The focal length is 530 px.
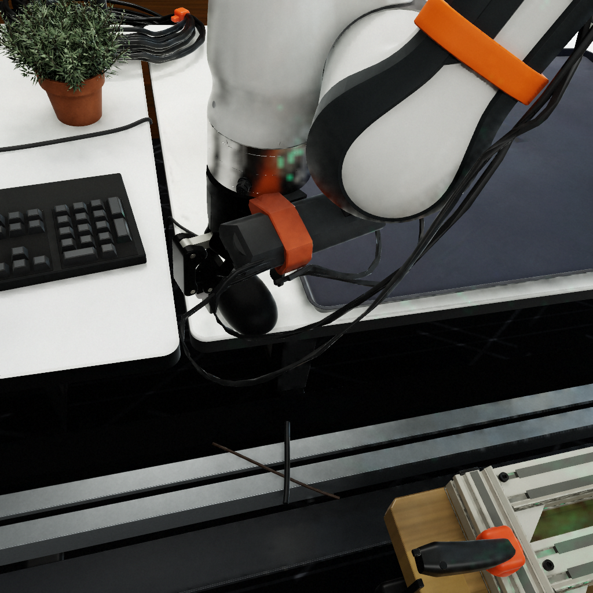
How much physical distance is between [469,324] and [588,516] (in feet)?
3.765

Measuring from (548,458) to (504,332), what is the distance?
1177mm

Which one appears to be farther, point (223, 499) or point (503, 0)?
point (223, 499)

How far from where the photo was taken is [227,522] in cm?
116.5

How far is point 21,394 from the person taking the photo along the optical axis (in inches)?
41.85

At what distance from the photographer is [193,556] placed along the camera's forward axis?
25.18 inches

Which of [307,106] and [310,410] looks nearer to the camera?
[307,106]

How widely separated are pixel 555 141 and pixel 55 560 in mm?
1216

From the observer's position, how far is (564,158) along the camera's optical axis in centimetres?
86.3

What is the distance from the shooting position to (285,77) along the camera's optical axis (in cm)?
34.4

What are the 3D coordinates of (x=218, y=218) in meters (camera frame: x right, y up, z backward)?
(-0.068, 0.068, -0.460)

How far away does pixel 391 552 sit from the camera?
116.3 centimetres

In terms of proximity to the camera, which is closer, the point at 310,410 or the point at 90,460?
the point at 90,460

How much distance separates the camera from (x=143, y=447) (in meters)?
0.677

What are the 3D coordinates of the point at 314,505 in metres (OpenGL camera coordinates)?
(0.024, -0.275, -0.695)

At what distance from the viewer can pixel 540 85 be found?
10.43 inches

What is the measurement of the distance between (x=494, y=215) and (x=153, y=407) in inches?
37.15
